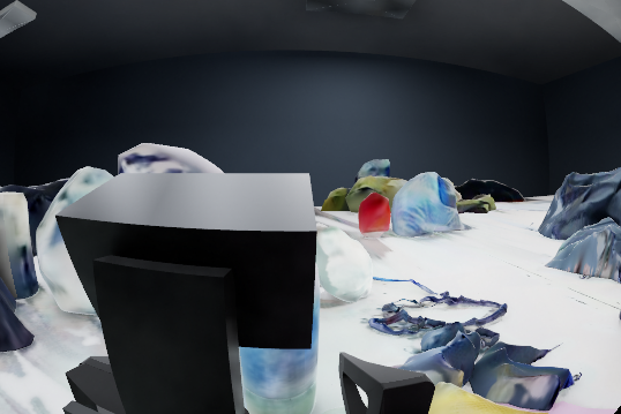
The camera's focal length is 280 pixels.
> Which way should you move, and how far in each direction, so you point directly at pixel x=43, y=236? Reply in plain English.
To line the gripper up with pixel x=43, y=236, it should move 33.5 cm left and 3.6 cm up.
> how much further does the gripper need to advance to be level with pixel x=358, y=279
Reply in plain English.
Looking down the gripper's axis, the fingertips are behind pixel x=358, y=279 by 26.3 cm.
> lateral delta fingertips to pixel x=358, y=279
Reply in plain English.
The horizontal offset in the image from the tool tip to pixel x=358, y=279 is 11.4 cm right.
